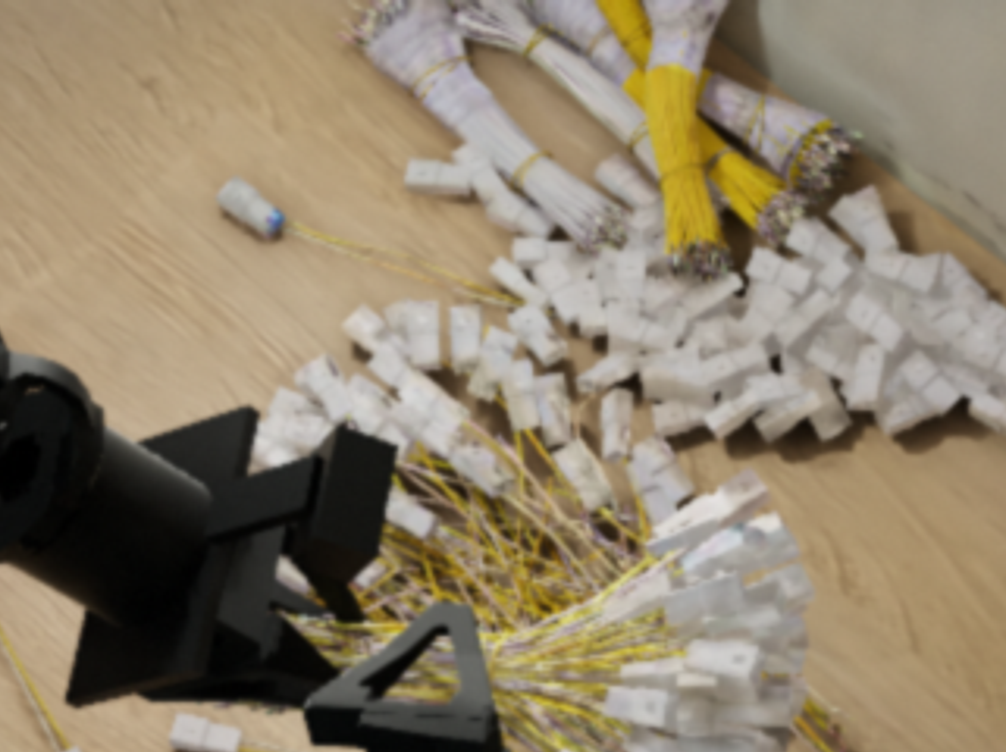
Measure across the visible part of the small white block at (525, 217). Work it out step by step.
Actual size: about 3.0 cm
Opposite edges: (492, 201), (552, 231)
Size in the image = sqrt((552 - 492)^2 + (231 - 201)^2) = 67 px
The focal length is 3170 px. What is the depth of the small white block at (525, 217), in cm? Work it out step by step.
Distance from the camera = focal length * actual size / size in the image = 3170 * 3.0 / 67 = 141.9 cm
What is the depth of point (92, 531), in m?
1.044
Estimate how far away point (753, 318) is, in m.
1.331
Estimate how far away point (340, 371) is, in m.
1.301
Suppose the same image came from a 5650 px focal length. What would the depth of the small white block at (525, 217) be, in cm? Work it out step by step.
Distance from the camera = focal length * actual size / size in the image = 5650 * 3.0 / 67 = 253.0 cm
